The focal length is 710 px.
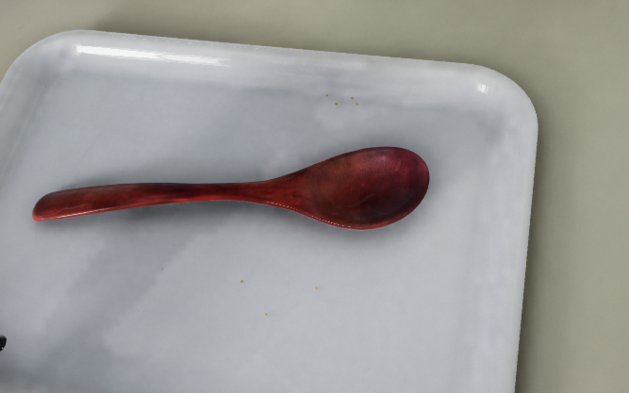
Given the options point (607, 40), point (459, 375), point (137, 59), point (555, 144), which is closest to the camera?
point (459, 375)

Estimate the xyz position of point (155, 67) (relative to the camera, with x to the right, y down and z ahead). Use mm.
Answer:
(-81, -65, 357)

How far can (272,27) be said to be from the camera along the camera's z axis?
368 millimetres

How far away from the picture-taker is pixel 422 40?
0.351 metres

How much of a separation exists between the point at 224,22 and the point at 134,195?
0.118 m

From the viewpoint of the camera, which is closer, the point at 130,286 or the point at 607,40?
the point at 130,286

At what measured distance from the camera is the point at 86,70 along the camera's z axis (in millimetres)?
366

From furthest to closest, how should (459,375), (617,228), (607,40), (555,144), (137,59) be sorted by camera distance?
(137,59) > (607,40) > (555,144) > (617,228) > (459,375)

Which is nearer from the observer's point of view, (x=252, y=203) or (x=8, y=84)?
(x=252, y=203)

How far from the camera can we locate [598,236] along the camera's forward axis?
29.1 cm

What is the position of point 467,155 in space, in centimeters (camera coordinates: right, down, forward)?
(6.7, -1.8, 31.3)

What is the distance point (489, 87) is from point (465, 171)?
0.042m

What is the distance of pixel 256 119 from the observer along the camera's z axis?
1.105ft

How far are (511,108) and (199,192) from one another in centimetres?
14.0

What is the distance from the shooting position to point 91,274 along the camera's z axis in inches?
12.13

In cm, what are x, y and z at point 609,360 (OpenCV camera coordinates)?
(11.0, 6.1, 26.7)

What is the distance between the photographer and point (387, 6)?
0.365 metres

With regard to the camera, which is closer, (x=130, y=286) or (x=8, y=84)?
(x=130, y=286)

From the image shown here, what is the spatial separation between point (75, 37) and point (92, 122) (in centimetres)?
5.0

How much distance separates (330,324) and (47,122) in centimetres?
17.9

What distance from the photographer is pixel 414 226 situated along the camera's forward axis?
299 mm

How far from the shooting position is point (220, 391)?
10.87 inches

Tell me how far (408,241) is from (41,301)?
15.9 cm
